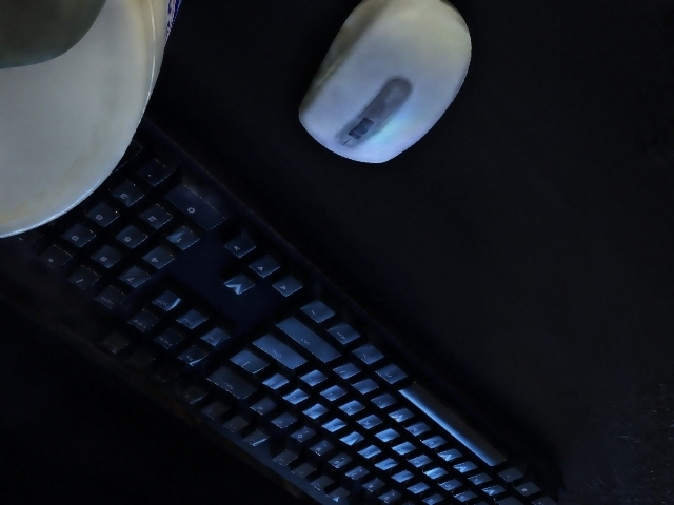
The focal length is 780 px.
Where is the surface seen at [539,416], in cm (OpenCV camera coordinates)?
(14.9, 12.0, 56.8)

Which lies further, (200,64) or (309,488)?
(309,488)

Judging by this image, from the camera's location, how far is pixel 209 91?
0.394 metres

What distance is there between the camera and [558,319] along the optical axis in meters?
0.502

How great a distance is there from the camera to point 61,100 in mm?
161

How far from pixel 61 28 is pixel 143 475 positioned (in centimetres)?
30.6

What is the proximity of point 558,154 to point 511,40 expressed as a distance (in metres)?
0.074

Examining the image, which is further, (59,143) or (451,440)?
(451,440)

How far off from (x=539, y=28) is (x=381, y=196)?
123 millimetres

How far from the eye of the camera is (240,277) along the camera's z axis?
16.99 inches

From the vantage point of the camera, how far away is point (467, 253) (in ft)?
1.525

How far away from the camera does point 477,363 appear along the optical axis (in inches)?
20.88

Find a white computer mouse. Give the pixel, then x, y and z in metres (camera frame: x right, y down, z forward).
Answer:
(364, 77), at (0.013, -0.080, 0.353)

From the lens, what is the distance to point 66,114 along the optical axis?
0.535 ft

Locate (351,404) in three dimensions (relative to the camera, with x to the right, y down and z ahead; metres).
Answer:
(0.009, 0.099, 0.502)

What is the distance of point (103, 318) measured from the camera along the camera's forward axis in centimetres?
45.4

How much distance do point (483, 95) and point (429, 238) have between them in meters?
0.097

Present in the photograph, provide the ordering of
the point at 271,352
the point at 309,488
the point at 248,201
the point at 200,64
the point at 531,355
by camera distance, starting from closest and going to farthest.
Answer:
1. the point at 200,64
2. the point at 248,201
3. the point at 271,352
4. the point at 531,355
5. the point at 309,488
